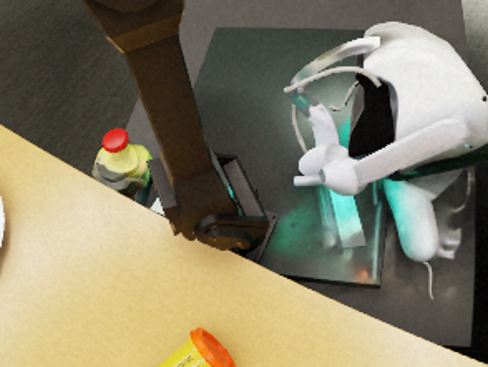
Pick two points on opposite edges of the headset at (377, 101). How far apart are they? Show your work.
Actual size ≈ 13.4 cm
Endpoints: (354, 39), (404, 173)
Size in pixels = √((404 - 354)² + (173 - 39)²) = 143 px
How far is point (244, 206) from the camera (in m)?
0.482
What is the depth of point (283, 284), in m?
0.458
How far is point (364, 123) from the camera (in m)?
0.462
